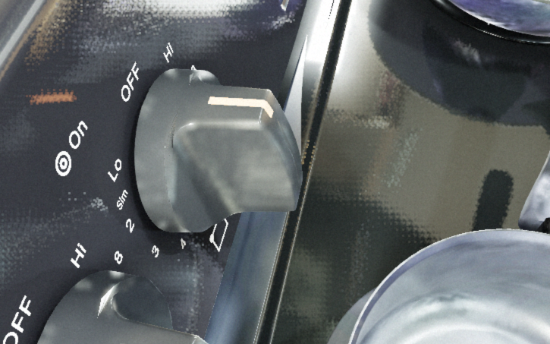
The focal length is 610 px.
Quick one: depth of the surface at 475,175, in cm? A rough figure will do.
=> 47 centimeters.
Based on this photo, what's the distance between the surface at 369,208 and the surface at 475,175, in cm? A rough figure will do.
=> 9 centimeters.
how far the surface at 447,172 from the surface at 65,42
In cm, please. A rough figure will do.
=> 37 centimeters.
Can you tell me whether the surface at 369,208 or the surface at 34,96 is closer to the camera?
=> The surface at 34,96.
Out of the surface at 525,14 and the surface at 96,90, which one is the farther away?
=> The surface at 525,14.
